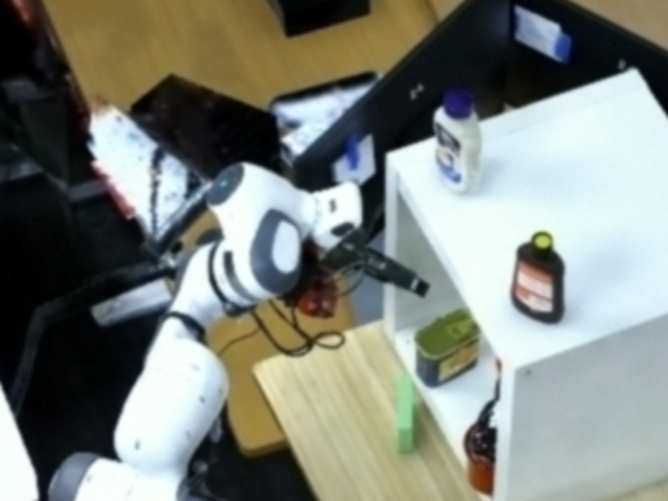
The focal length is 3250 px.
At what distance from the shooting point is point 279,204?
4.29m

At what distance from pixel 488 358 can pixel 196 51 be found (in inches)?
42.53

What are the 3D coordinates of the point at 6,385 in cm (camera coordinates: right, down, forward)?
(-61.0, 25.3, 606.3)

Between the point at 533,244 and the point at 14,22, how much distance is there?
1953 mm

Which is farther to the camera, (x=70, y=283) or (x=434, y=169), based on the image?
(x=70, y=283)

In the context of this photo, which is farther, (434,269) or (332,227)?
(434,269)

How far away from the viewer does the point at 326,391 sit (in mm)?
4793

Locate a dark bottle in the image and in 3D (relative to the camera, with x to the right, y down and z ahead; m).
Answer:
[531,296], at (0.263, 0.062, 4.326)

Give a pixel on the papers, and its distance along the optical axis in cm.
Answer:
(134,157), 546.0 cm

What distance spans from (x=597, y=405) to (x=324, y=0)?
1359 mm

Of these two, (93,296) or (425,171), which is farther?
(93,296)

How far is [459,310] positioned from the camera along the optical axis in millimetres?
4735

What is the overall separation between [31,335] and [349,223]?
0.69 meters

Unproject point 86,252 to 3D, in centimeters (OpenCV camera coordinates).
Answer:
(-47.7, 0.4, 626.1)

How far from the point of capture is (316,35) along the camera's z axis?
5.64 meters

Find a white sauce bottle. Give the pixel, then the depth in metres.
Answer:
(459, 159), 4.434 metres

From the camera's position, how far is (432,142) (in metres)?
4.55

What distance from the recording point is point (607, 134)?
14.964 feet

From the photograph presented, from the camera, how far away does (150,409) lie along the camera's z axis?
13.310 ft

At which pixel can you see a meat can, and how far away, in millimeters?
(442, 353), 4691 millimeters

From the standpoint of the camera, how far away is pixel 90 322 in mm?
6157
